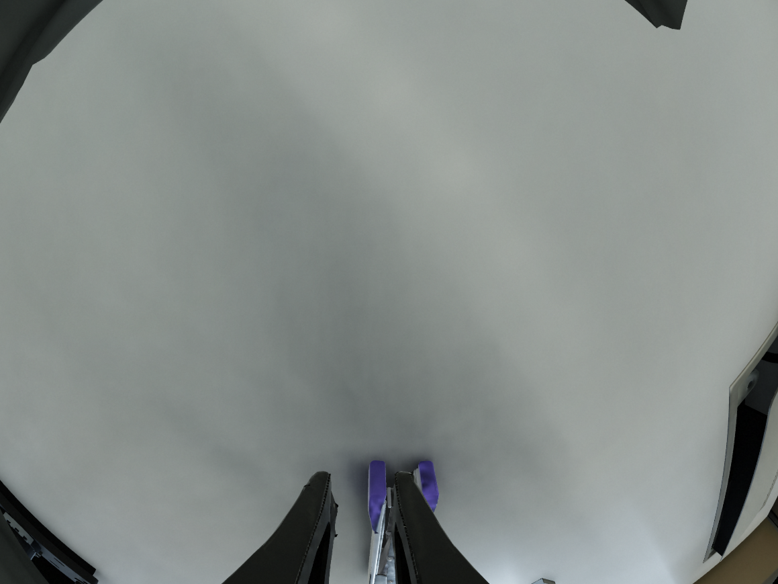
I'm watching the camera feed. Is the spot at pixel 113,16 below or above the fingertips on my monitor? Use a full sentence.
The spot at pixel 113,16 appears above the fingertips in the image.
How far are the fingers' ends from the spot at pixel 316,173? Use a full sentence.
The distance from the fingertips to the spot at pixel 316,173 is 8.8 centimeters.
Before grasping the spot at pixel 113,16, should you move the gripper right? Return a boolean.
False
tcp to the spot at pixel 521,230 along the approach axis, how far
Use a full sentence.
In the pointing direction, the distance still to close between the jaws and the spot at pixel 521,230 is 2.7 centimeters.
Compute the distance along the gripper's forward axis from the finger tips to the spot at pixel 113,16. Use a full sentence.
Looking down the gripper's axis, the fingertips are behind the spot at pixel 113,16 by 3.1 centimeters.
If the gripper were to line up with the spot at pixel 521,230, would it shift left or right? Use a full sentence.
In this image, the spot at pixel 521,230 sits on the gripper's right.
